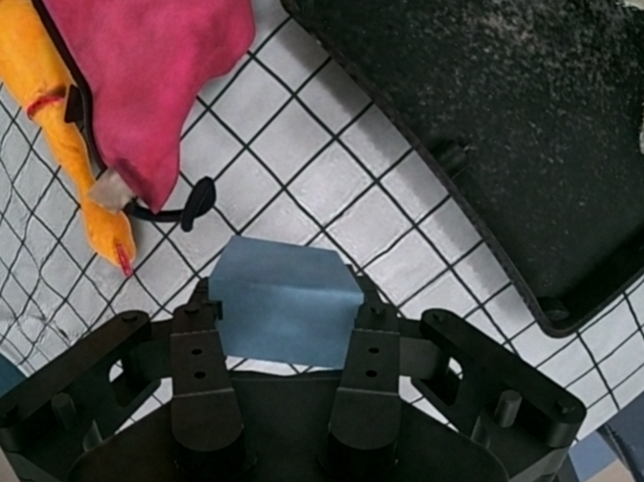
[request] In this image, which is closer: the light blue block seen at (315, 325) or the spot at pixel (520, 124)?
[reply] light blue block seen at (315, 325)
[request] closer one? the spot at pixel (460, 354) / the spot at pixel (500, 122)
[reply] spot at pixel (460, 354)
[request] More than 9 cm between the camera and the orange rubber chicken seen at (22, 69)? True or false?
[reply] true
